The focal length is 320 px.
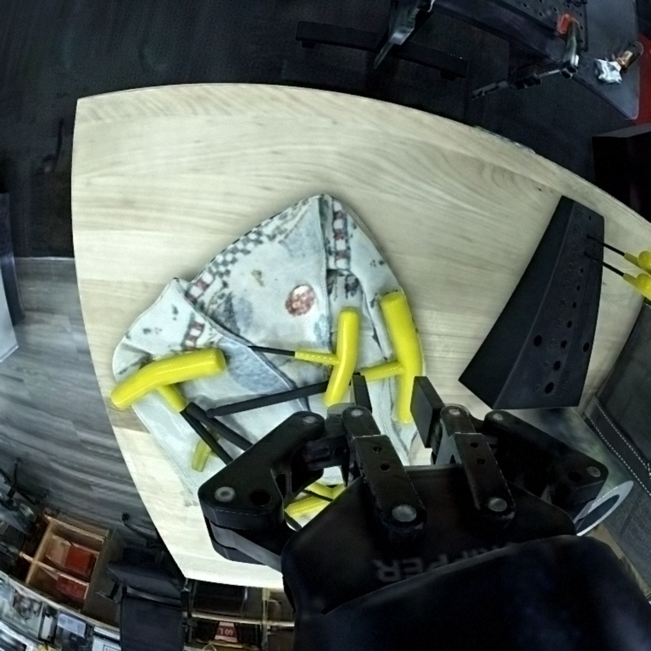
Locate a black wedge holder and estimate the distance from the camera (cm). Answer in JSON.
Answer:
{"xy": [522, 369], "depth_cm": 23.6}

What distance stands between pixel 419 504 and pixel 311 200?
0.175 metres

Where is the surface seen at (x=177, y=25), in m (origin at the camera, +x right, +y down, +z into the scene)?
(-0.514, -1.045, 0.677)

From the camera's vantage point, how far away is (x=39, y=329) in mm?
1133

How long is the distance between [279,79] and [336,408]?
109.7cm

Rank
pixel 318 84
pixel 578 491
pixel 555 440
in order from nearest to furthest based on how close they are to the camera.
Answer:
pixel 578 491, pixel 555 440, pixel 318 84

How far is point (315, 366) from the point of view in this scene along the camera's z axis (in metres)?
0.259

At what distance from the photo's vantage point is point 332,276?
0.718ft

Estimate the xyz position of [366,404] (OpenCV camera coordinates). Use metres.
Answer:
(0.017, 0.034, 0.133)

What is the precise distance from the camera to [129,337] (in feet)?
0.714

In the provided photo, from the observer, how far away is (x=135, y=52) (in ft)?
2.292

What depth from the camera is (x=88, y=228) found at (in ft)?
0.649

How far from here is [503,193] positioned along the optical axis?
0.210m

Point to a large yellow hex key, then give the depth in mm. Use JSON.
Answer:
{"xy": [165, 368], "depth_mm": 230}

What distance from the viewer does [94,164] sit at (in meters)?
0.177

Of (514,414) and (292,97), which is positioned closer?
(292,97)

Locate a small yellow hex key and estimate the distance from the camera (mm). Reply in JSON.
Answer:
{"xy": [348, 320], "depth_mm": 226}

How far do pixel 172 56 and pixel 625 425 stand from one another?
57.17 inches

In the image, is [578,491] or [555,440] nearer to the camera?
[578,491]

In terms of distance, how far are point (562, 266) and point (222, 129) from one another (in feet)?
0.923
